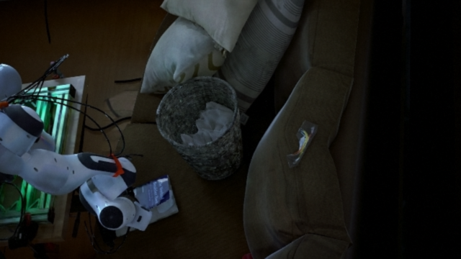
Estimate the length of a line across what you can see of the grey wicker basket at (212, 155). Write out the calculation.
Physical size ≈ 26.0 cm
Opposite edges: (160, 133), (240, 124)
Size in pixels = √((240 − 160)² + (133 − 124)²) = 81 px
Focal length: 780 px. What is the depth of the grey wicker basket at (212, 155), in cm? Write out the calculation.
Depth = focal length × physical size / size in pixels = 780 × 26.0 / 81 = 250.4 cm
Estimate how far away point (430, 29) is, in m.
3.285
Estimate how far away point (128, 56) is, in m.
3.699
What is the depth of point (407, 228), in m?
2.862
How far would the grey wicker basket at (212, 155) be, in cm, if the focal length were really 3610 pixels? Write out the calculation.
Depth = focal length × physical size / size in pixels = 3610 × 26.0 / 81 = 1158.8 cm
